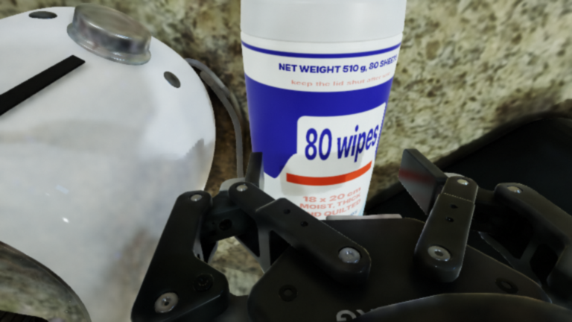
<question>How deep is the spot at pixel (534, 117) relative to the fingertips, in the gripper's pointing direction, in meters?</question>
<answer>approx. 0.116 metres</answer>
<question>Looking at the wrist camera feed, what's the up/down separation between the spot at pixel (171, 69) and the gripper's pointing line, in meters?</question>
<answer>up 0.048 metres</answer>
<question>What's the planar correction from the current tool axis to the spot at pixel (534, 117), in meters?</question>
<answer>right 0.240 metres, down 0.011 metres</answer>
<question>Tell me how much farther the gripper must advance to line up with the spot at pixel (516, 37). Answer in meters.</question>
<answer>approx. 0.104 metres</answer>
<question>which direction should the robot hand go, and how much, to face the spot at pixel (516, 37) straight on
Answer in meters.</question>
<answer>right 0.181 metres, up 0.067 metres</answer>
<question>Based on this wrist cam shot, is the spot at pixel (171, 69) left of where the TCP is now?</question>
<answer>yes</answer>
